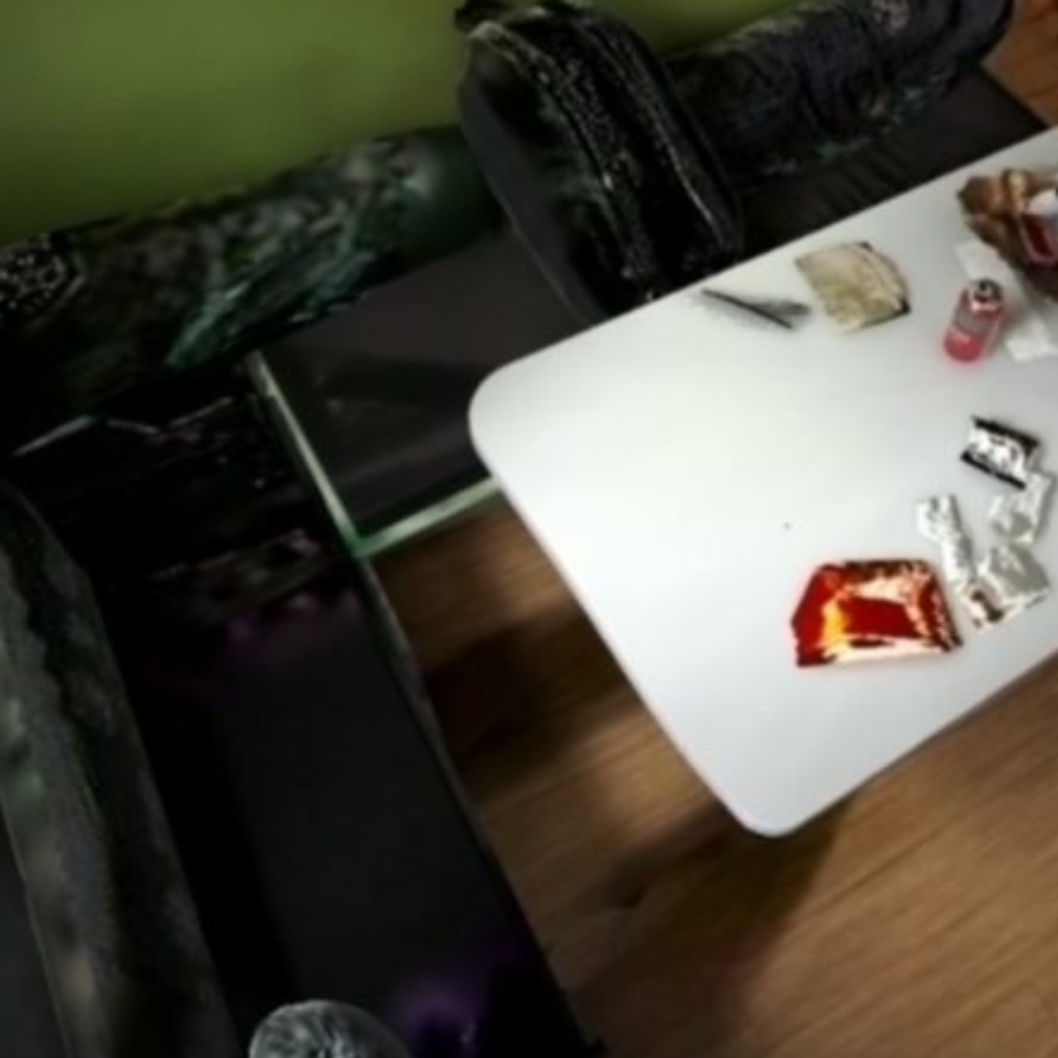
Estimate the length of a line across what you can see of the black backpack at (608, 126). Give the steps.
Real span ~ 34.7 cm
Edges: (494, 192), (676, 88)
Span in pixels = sqrt((676 - 494)**2 + (192 - 88)**2) = 210 px
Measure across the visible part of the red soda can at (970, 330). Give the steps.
Real span ~ 12.4 cm
Edges: (959, 359), (991, 280)
Span in pixels = sqrt((991 - 959)**2 + (359 - 280)**2) = 85 px
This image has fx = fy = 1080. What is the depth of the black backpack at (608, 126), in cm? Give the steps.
Distance = focal length * real span / span in pixels = 1080 * 34.7 / 210 = 178.5 cm
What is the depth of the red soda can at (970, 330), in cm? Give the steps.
Distance = focal length * real span / span in pixels = 1080 * 12.4 / 85 = 157.6 cm
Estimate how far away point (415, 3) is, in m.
1.734
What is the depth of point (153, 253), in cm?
158.0
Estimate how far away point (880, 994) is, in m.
1.838
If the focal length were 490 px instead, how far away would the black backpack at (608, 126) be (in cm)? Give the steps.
Distance = focal length * real span / span in pixels = 490 * 34.7 / 210 = 81.0 cm
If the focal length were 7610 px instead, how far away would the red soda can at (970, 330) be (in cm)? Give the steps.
Distance = focal length * real span / span in pixels = 7610 * 12.4 / 85 = 1110.2 cm
